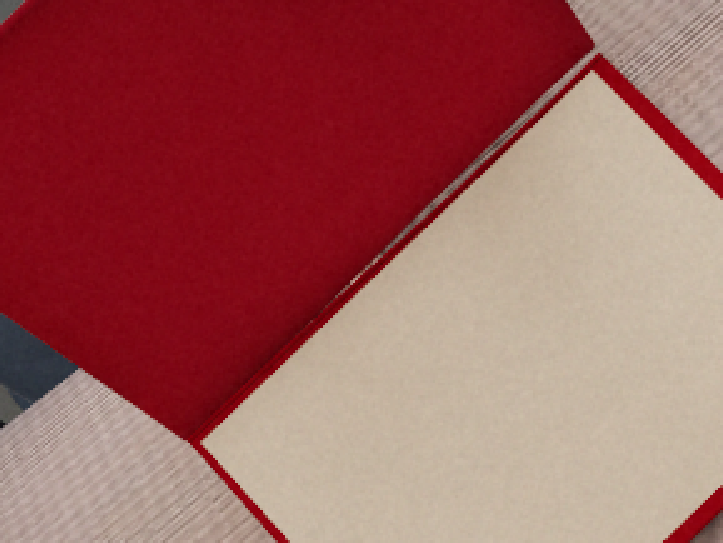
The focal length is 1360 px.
Measured point to point, the spot at [661, 444] and the red certificate booklet at [501, 441] are 6.0 centimeters apart.
Looking through the camera, the spot at [594, 389] is about 50.2 centimeters away.
The distance from the camera to the red certificate booklet at [501, 441] is 50.7 centimeters.
